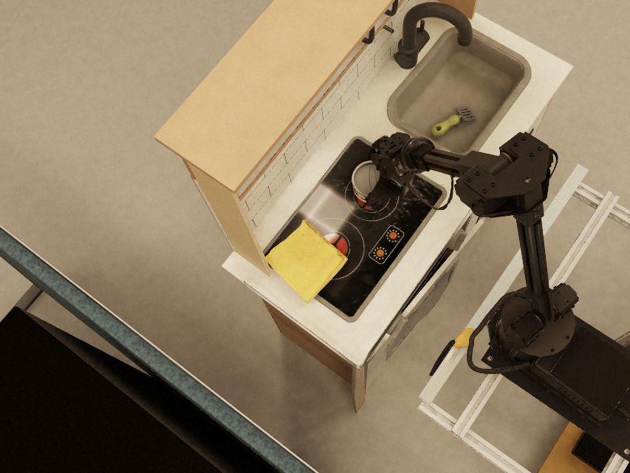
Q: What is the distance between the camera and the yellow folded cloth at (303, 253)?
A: 1.16 metres
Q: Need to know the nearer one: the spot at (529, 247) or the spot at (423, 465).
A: The spot at (529, 247)
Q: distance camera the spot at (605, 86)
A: 2.00 metres
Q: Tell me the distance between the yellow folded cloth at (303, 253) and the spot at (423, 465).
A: 0.80 metres
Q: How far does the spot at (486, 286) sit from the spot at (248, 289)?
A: 0.62 metres
